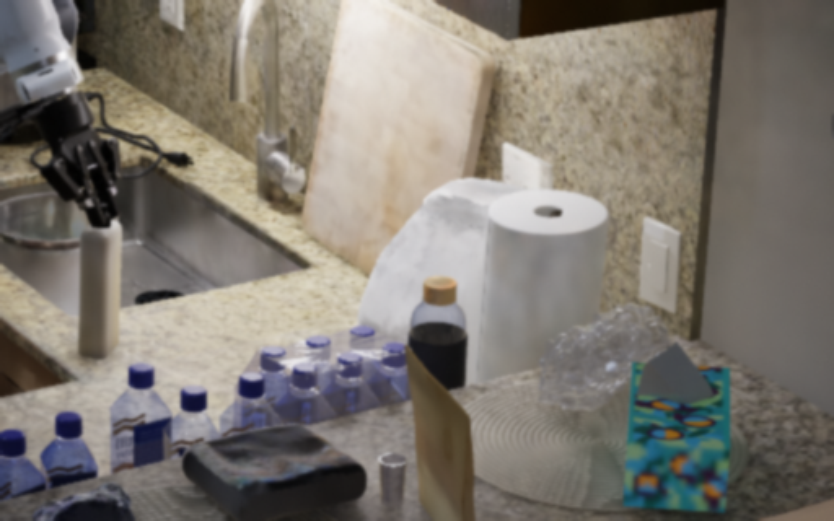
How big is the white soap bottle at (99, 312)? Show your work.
Real size ~ 18.4 cm
Edges: (98, 359), (101, 227)
Apparent size = sqrt((101 - 98)**2 + (359 - 227)**2) = 132 px
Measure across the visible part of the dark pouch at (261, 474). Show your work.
Real size ~ 17.3 cm
Edges: (200, 489), (348, 454)
Apparent size = sqrt((348 - 200)**2 + (489 - 454)**2) = 152 px
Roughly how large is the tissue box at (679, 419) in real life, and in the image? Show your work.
Real size ~ 18.0 cm
Edges: (674, 509), (684, 351)
Apparent size = sqrt((684 - 674)**2 + (509 - 351)**2) = 158 px
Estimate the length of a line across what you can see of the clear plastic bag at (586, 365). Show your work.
Real size ~ 17.5 cm
Edges: (539, 396), (661, 318)
Apparent size = sqrt((661 - 539)**2 + (396 - 318)**2) = 145 px
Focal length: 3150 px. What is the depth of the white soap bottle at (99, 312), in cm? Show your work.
Distance = focal length * real size / apparent size = 3150 * 18.4 / 132 = 439.1 cm
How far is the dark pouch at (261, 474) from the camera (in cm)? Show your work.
Distance = focal length * real size / apparent size = 3150 * 17.3 / 152 = 358.5 cm
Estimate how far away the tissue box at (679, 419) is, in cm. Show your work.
Distance = focal length * real size / apparent size = 3150 * 18.0 / 158 = 358.9 cm
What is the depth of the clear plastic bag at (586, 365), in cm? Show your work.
Distance = focal length * real size / apparent size = 3150 * 17.5 / 145 = 380.2 cm
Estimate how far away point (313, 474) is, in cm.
352.5
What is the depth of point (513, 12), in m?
3.676
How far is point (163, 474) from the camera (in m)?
3.628
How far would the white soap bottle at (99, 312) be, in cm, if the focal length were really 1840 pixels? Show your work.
Distance = focal length * real size / apparent size = 1840 * 18.4 / 132 = 256.5 cm
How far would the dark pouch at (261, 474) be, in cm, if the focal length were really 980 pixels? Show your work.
Distance = focal length * real size / apparent size = 980 * 17.3 / 152 = 111.5 cm
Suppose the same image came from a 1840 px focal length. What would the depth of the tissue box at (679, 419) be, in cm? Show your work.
Distance = focal length * real size / apparent size = 1840 * 18.0 / 158 = 209.6 cm
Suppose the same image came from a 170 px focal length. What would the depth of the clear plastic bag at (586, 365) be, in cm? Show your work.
Distance = focal length * real size / apparent size = 170 * 17.5 / 145 = 20.5 cm
